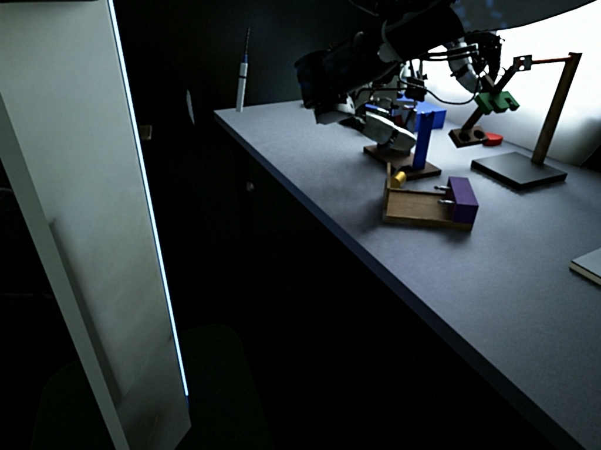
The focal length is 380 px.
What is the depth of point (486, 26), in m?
0.34
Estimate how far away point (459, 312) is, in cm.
47.4
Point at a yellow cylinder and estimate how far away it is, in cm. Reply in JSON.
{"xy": [394, 180], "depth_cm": 74.3}
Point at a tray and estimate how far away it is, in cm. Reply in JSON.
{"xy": [399, 204], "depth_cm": 68.6}
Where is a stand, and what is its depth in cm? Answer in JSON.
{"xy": [519, 164], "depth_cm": 81.3}
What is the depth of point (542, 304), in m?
0.48
